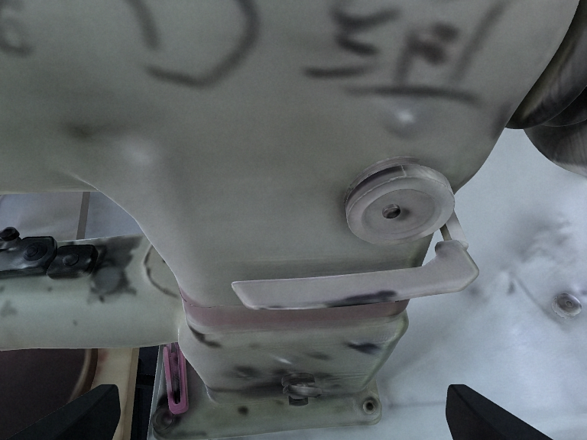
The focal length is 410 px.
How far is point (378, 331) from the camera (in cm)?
26.3
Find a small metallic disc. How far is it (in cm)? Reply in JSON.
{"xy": [568, 306], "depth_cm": 43.4}
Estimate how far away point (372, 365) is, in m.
0.304
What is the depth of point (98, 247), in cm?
30.5
